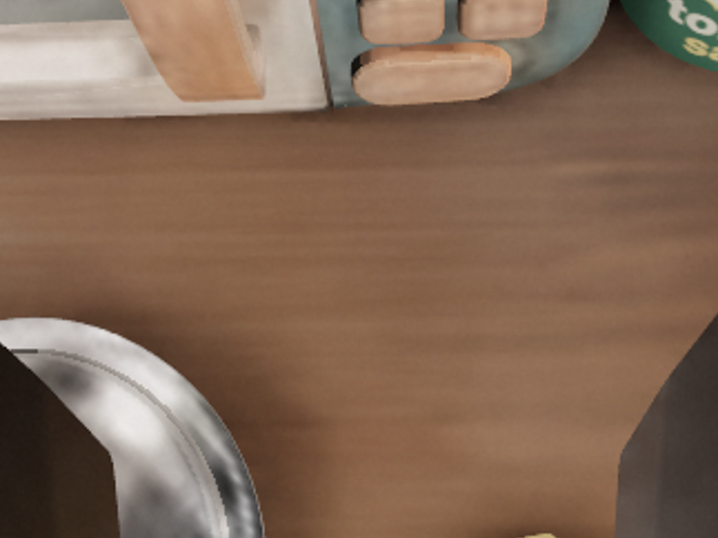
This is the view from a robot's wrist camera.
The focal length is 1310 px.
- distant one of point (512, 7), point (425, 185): point (425, 185)
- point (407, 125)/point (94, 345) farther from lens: point (407, 125)
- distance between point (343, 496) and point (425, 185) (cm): 7.4
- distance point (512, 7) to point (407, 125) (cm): 5.5
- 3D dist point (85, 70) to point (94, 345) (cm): 6.9
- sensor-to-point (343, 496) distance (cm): 27.9
